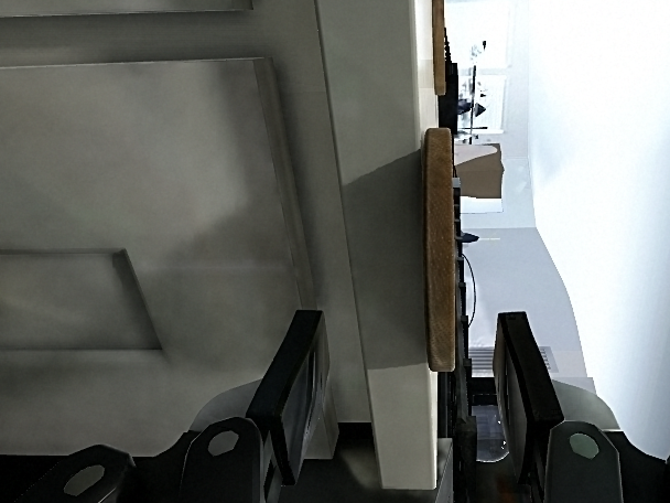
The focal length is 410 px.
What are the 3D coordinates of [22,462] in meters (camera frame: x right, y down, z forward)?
(-0.196, 0.137, 0.330)

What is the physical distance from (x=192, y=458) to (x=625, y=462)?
7.6 cm

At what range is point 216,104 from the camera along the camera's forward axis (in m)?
0.168

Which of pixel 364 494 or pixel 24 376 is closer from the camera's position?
pixel 364 494

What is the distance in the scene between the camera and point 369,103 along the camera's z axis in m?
0.136

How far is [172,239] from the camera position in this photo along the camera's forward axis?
0.203m

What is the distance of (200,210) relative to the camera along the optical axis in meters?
0.192

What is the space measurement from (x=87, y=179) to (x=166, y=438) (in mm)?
157

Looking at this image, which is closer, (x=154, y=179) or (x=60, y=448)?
(x=154, y=179)

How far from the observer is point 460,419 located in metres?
0.284

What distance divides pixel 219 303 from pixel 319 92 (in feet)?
0.358

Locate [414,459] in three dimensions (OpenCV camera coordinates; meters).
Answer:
(0.044, 0.108, 0.215)

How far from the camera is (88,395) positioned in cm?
26.6

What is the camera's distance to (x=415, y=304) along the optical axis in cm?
17.0

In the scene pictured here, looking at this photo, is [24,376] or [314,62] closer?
[314,62]

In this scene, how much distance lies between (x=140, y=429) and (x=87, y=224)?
13.0 cm

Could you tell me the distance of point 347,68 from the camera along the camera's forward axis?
0.133 meters
